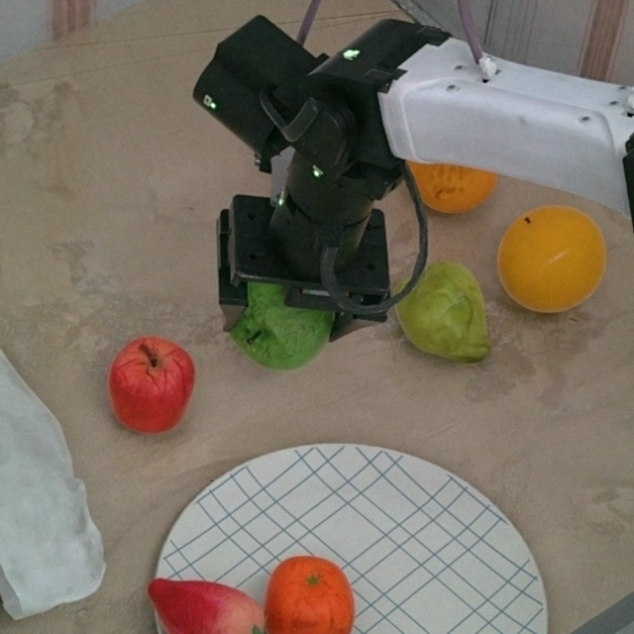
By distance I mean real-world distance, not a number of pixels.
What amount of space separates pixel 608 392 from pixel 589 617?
0.637 ft

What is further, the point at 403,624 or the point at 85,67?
the point at 85,67

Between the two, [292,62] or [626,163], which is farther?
[292,62]

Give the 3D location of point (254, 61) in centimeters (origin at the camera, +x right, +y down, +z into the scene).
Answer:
(-3.8, -15.3, 141.5)

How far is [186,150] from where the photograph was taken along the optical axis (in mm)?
1786

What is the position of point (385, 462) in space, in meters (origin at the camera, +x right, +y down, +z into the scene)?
(0.046, 0.098, 1.590)

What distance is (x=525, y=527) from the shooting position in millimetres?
1581

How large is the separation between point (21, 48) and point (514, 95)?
2.130 feet

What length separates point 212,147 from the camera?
1.791 m

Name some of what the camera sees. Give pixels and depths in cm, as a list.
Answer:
- yellow-orange round fruit (567, 256): 165.6 cm
- red apple (159, 393): 156.4 cm
- yellow-green fruit (433, 322): 163.6 cm

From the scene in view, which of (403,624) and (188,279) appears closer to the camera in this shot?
(403,624)

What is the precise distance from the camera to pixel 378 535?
61.29 inches

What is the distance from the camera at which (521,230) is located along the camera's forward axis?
167.2 cm

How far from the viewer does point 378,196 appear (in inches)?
55.60

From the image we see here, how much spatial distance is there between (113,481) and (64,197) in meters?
0.265

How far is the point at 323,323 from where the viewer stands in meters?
1.555

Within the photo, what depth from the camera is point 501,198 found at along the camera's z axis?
1784 mm

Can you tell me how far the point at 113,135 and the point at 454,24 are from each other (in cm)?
35.3
